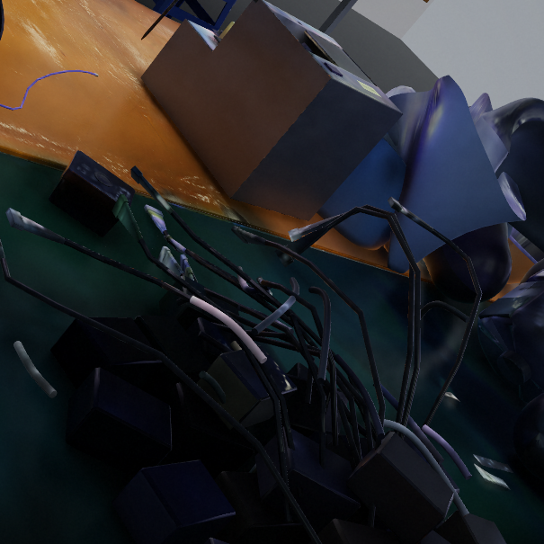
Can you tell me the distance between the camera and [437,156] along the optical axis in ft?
3.516

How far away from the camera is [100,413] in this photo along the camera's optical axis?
0.551m

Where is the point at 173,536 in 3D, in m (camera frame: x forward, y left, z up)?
(0.527, 0.049, -0.131)

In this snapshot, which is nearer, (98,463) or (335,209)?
(98,463)

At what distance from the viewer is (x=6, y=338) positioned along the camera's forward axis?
59.5 centimetres

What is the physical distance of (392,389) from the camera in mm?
921

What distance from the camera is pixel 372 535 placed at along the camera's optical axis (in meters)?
0.575

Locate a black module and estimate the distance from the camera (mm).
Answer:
[97,418], 553 mm

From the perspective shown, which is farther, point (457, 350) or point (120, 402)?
point (457, 350)

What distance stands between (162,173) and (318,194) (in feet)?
0.637

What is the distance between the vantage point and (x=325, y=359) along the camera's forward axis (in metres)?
0.597

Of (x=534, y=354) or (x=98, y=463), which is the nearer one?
(x=98, y=463)

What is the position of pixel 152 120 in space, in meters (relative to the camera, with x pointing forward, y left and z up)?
(1.010, 0.115, 0.145)

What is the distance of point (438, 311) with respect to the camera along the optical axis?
46.56 inches

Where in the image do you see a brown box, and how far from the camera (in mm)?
(264, 114), 970 mm

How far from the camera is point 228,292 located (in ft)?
2.772

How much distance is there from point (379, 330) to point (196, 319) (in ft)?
1.125

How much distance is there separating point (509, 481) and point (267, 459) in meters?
0.465

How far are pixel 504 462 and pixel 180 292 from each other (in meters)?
0.465
